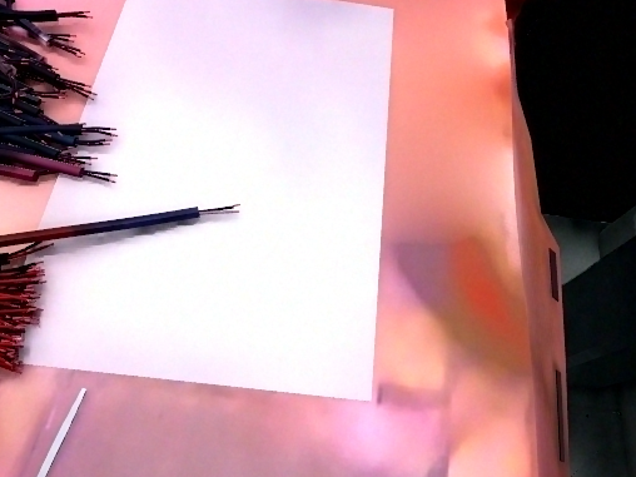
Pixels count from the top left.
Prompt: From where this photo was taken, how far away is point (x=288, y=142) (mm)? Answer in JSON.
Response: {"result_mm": 328}

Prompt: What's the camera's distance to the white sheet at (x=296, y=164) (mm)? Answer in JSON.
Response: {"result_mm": 321}

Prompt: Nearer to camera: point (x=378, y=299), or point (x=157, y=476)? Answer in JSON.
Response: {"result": "point (x=157, y=476)"}

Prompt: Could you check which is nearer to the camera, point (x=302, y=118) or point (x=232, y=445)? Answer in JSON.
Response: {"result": "point (x=232, y=445)"}

